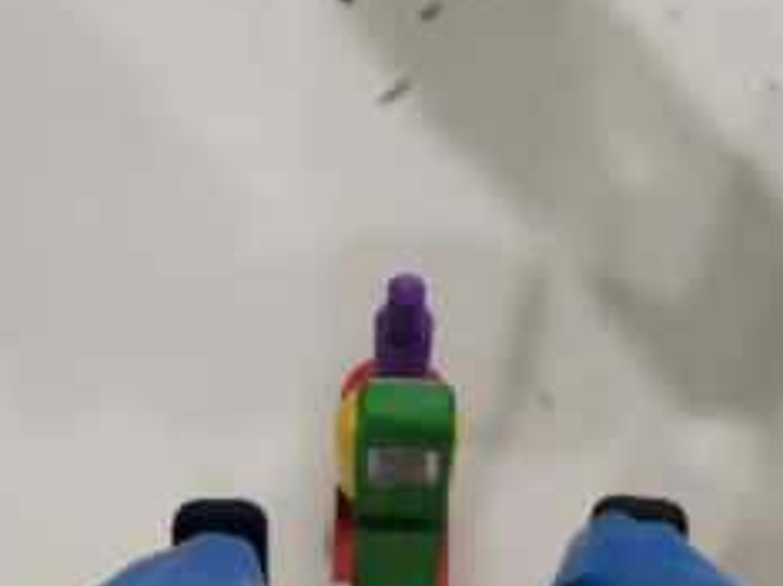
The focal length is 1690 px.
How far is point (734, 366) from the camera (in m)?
0.39
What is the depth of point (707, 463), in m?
0.38
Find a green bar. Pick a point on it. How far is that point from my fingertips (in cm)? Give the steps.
Where the fingertips would meet: pixel (365, 570), depth ≈ 18.7 cm
Green bar: pixel (419, 447), depth ≈ 27.3 cm
Forward = object depth - fingertip depth = 27.3 - 18.7 = 8.6 cm
Right of the fingertips ≈ 1.0 cm
Down from the fingertips ≈ -1.5 cm
Distance = √(forward² + right² + down²) = √(8.6² + 1.0² + (-1.5)²) = 8.8 cm
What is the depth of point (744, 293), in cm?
40.5
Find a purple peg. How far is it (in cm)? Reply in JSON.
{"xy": [413, 353], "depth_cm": 31.4}
